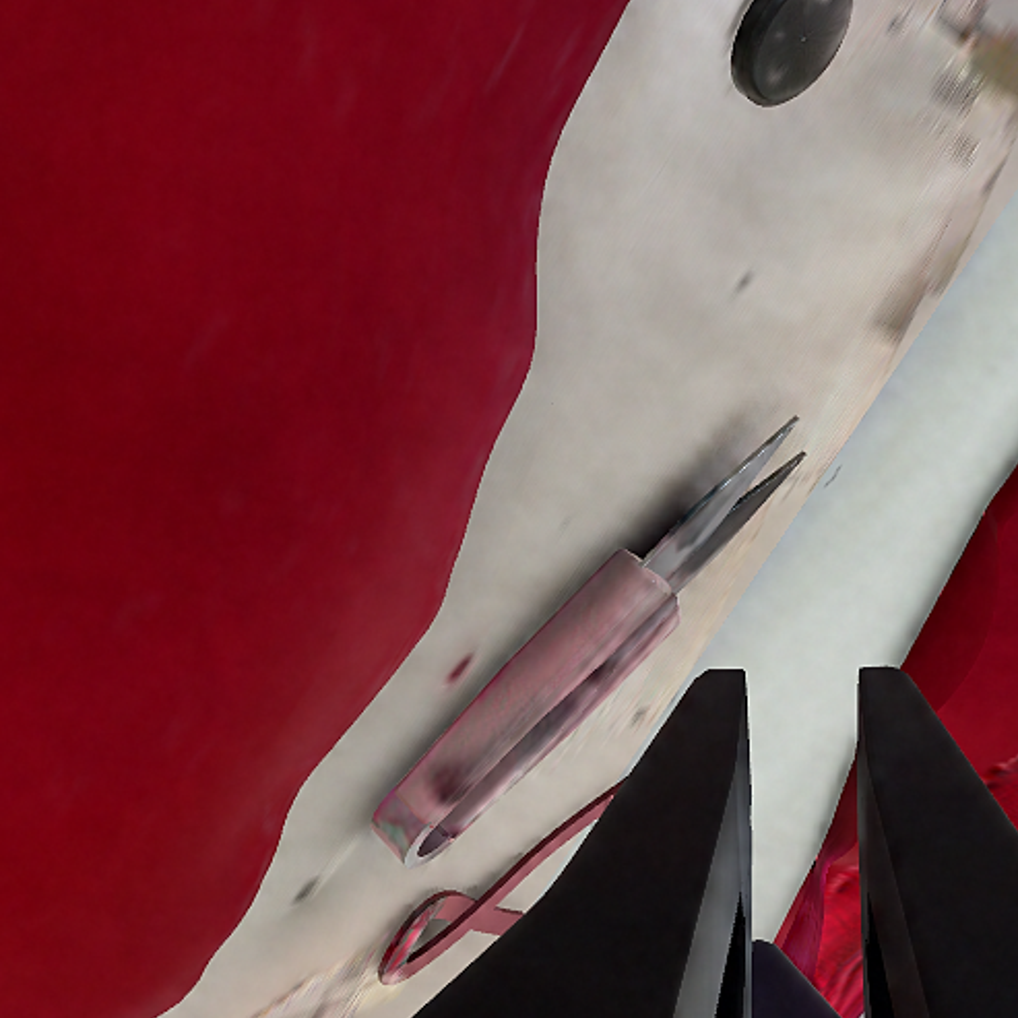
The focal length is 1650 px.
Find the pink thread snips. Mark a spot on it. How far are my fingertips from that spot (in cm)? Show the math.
Where the fingertips would meet: at (803, 736), depth ~ 11.5 cm
Pink thread snips: at (601, 626), depth ~ 29.1 cm
Forward = object depth - fingertip depth = 29.1 - 11.5 = 17.6 cm
Right of the fingertips ~ -3.0 cm
Down from the fingertips ~ 1.0 cm
Total distance = sqrt(forward**2 + right**2 + down**2) = sqrt(17.6**2 + (-3.0)**2 + 1.0**2) = 17.9 cm
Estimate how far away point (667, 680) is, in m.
0.355
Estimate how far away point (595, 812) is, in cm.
36.6
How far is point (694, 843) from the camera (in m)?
0.083
